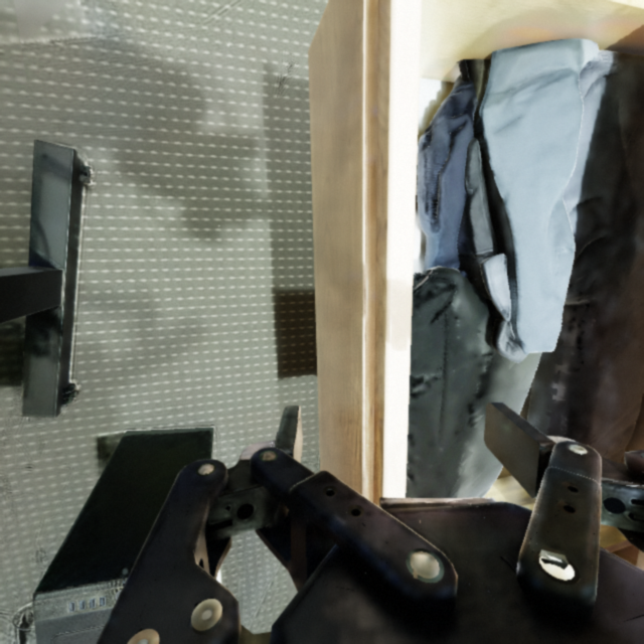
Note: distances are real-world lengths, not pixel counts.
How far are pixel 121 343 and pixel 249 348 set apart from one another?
327 mm

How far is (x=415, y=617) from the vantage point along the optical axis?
60 mm

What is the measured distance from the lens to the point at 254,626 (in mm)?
1144

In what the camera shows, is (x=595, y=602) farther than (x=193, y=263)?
No

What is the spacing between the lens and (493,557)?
71 millimetres

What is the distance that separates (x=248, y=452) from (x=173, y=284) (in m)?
0.84

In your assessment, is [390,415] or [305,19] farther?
[305,19]

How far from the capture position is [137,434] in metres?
0.89

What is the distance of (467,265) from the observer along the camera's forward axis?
0.36m

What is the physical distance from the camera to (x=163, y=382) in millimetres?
908

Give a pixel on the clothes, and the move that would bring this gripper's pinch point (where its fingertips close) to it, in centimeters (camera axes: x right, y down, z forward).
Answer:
(534, 167), offset (17.4, -19.3, 15.5)

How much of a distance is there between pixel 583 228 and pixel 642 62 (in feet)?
0.54

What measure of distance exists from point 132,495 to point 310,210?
2.621 ft

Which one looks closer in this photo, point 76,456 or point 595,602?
point 595,602

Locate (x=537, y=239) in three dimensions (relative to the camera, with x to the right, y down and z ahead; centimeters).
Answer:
(20.6, -7.8, 31.5)

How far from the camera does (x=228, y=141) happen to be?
2.752ft

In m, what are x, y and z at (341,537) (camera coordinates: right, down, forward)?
(0.004, 0.048, 0.073)

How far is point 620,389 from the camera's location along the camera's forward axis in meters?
0.46
